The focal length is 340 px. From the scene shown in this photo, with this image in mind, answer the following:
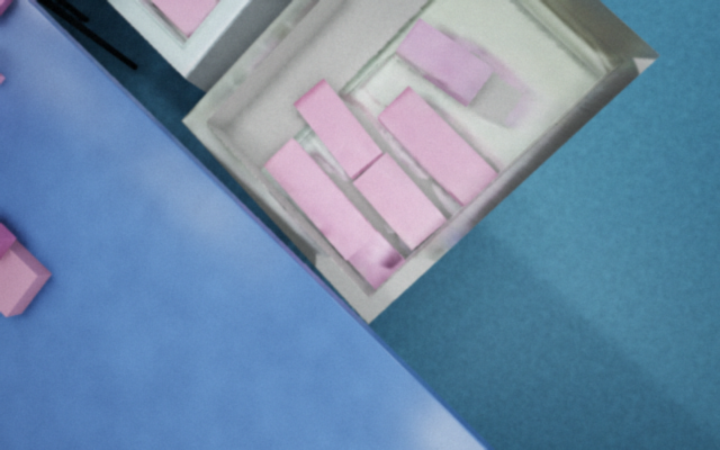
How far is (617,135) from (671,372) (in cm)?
72.8

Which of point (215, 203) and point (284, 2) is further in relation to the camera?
point (284, 2)

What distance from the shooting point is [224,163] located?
49.5 centimetres

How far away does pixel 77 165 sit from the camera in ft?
1.385

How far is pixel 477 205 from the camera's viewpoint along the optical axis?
17.77 inches

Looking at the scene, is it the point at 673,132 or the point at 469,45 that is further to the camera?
the point at 673,132

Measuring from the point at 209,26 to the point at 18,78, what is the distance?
0.263 meters

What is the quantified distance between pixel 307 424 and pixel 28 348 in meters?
0.367

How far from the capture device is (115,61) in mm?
1223

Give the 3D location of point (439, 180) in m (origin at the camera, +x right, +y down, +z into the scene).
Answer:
(0.112, -0.063, 0.487)

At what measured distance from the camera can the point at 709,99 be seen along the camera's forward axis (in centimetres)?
100.8

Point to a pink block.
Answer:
(416, 138)

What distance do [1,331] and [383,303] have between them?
489 mm

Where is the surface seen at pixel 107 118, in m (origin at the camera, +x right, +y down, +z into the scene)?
(-0.307, -0.129, 0.417)

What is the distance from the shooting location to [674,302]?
3.355ft

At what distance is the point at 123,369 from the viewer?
41.7 cm

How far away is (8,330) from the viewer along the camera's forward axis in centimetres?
43.5

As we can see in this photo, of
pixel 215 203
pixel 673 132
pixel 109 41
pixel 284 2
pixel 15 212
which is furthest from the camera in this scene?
pixel 109 41
